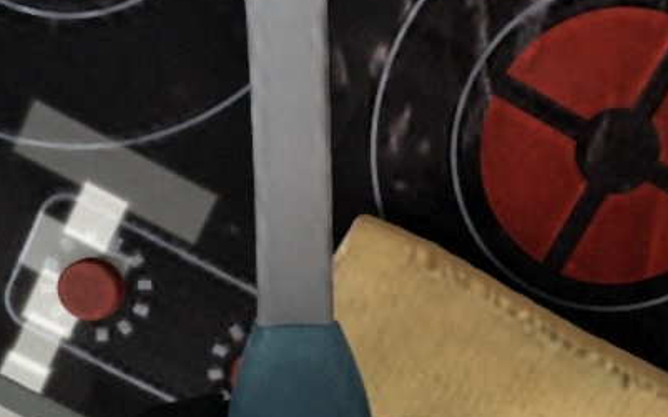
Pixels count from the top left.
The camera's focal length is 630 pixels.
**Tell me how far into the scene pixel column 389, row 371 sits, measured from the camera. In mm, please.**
Close to 112 millimetres.

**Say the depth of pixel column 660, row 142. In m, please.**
Its depth is about 0.113 metres.

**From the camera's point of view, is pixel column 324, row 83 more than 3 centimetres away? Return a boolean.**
True

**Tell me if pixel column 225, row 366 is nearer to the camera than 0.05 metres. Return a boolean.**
False

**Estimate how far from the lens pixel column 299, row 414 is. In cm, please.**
It's about 7.4 centimetres away.

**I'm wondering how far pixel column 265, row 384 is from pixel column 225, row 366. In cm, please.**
That's roughly 5.6 centimetres.

